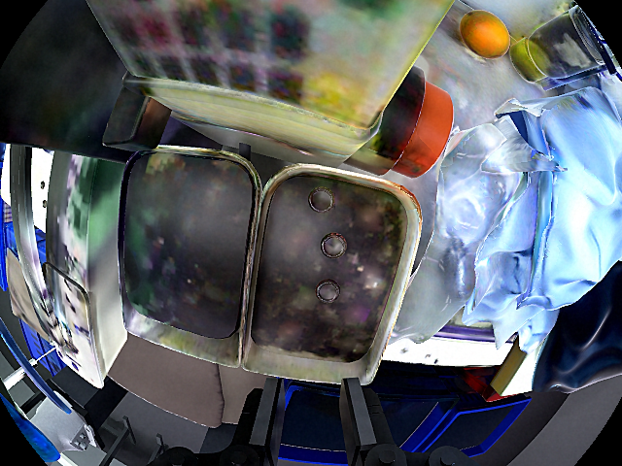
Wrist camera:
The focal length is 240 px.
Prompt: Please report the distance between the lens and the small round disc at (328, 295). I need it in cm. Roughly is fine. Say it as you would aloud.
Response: Thirteen centimetres.

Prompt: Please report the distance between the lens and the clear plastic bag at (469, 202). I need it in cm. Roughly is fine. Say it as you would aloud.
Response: Eighteen centimetres.

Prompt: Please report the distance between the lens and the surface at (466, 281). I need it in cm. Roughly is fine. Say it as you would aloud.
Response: Twenty centimetres.

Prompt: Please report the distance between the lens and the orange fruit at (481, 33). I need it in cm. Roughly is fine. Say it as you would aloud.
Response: Sixteen centimetres.

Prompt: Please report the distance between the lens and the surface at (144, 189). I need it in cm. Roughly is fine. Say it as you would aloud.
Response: Eleven centimetres.

